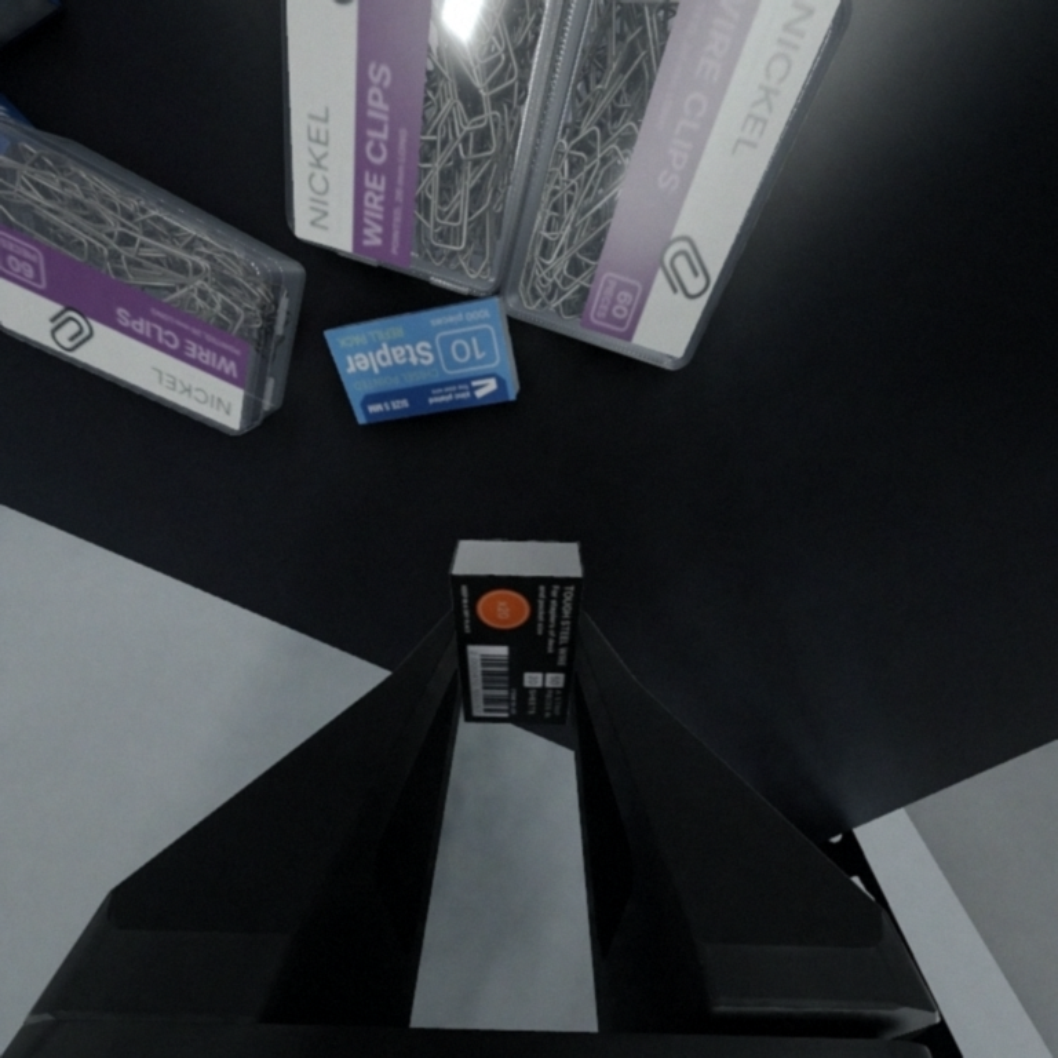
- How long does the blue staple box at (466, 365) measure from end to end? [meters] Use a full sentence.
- Taking its longest dimension, the blue staple box at (466, 365) measures about 0.052 m.
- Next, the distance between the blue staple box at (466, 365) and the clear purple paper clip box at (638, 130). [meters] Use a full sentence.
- The Euclidean distance from the blue staple box at (466, 365) to the clear purple paper clip box at (638, 130) measures 0.064 m.
